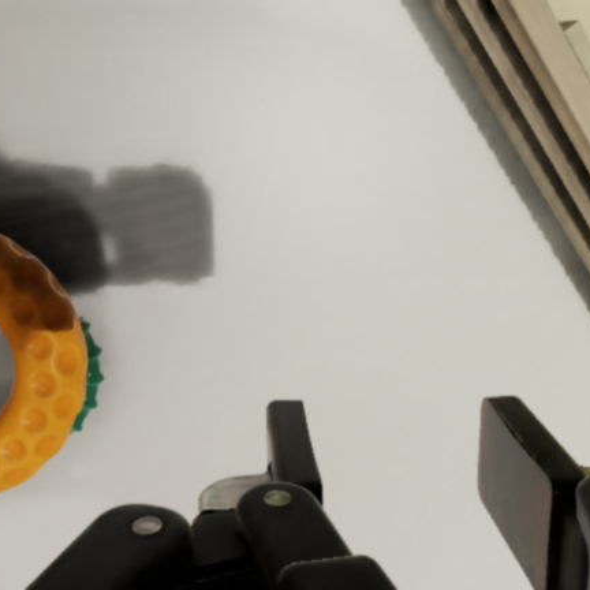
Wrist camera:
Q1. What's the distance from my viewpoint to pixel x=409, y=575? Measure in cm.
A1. 34 centimetres

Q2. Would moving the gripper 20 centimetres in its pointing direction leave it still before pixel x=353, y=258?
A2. no

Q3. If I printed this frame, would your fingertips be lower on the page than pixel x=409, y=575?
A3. no

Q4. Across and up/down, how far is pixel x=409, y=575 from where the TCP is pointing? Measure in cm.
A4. right: 4 centimetres and down: 13 centimetres

